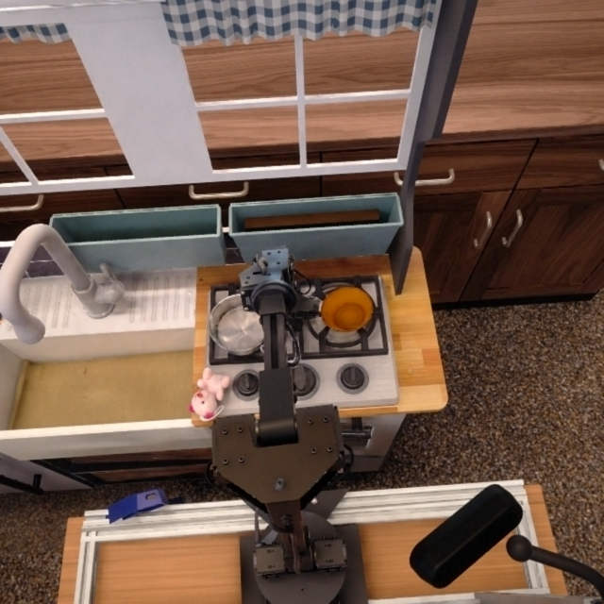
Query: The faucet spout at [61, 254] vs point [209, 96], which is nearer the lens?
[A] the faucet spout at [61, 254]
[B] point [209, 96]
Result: A
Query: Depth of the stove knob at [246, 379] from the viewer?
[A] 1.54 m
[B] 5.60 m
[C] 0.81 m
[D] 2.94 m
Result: C
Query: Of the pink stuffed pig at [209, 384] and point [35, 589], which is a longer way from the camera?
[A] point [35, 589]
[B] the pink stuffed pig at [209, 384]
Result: A
